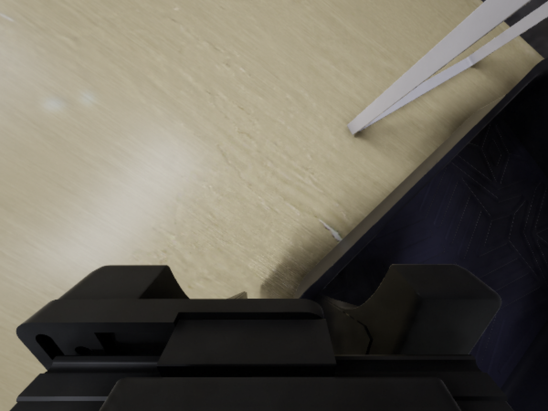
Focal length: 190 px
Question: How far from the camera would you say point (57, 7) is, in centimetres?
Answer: 16.9cm

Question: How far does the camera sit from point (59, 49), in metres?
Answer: 0.167m

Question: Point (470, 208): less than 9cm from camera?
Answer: no

